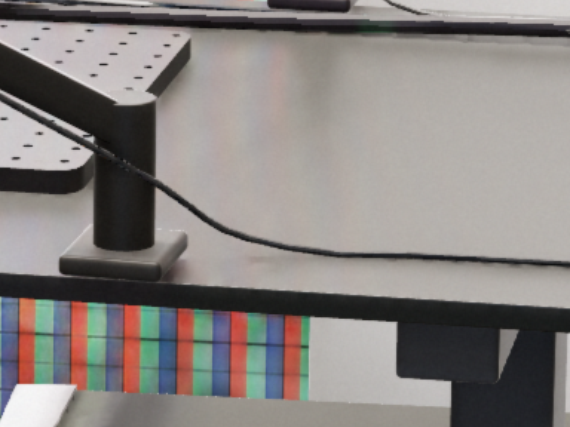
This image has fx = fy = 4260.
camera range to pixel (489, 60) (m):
2.45
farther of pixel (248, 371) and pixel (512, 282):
pixel (248, 371)
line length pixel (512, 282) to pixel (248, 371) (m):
1.18
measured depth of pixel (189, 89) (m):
2.38
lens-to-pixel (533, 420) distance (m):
2.29
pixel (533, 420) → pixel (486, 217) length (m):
0.19
